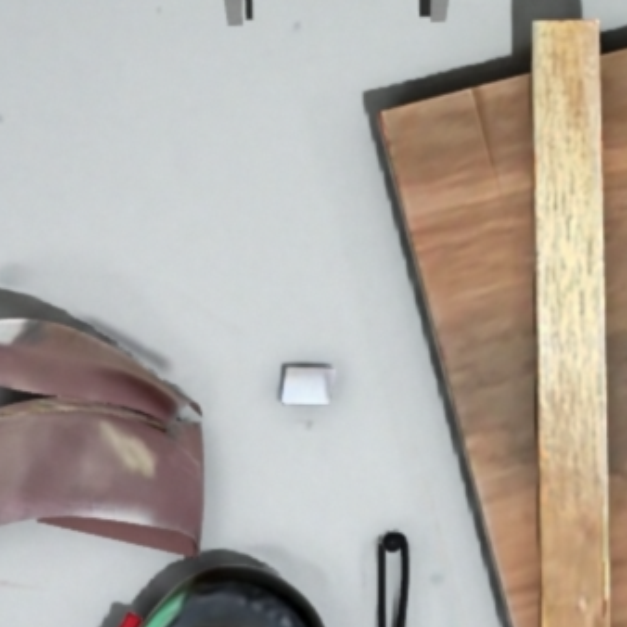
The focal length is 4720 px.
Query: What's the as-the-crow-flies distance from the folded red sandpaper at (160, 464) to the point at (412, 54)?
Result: 0.15 m
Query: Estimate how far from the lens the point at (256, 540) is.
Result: 1.44 m
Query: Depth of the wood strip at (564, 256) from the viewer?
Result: 1.42 m
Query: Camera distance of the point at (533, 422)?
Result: 1.42 m
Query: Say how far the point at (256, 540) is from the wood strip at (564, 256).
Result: 0.13 m
